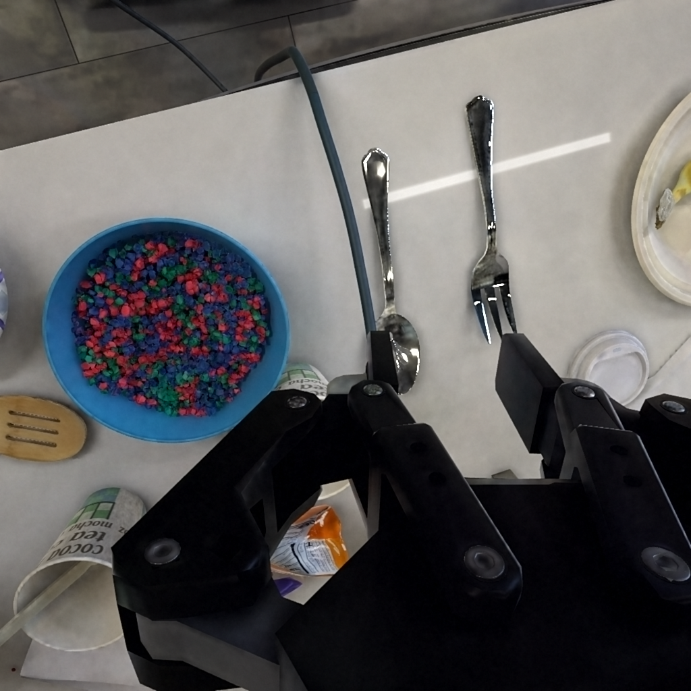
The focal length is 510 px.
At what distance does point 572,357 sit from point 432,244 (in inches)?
7.92

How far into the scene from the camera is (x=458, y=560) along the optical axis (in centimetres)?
7.2

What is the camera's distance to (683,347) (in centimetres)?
55.6

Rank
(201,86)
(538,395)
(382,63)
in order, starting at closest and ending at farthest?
(538,395), (382,63), (201,86)

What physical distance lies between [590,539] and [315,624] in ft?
0.155

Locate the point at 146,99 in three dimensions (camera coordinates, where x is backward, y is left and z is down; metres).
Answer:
(-1.137, 0.444, -0.547)

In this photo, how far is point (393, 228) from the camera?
1.496ft

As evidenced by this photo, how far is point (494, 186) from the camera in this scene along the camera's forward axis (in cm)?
46.2

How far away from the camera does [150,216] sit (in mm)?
415

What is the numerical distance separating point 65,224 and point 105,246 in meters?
0.066

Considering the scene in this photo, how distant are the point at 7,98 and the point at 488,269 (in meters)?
1.143

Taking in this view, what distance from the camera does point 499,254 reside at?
47.3cm

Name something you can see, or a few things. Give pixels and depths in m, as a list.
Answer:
- silver fork (476, 123): 0.437 m
- wooden slotted spoon (65, 436): 0.450 m
- blue-grey cord (314, 94): 0.379 m
- silver spoon (409, 337): 0.485 m

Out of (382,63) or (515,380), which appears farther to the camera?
(382,63)

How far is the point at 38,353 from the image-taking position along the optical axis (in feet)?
1.415

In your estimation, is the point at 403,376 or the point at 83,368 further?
the point at 403,376

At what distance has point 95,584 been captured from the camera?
17.68 inches

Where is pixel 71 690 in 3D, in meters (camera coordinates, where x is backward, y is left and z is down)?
(-0.546, 0.293, 0.369)
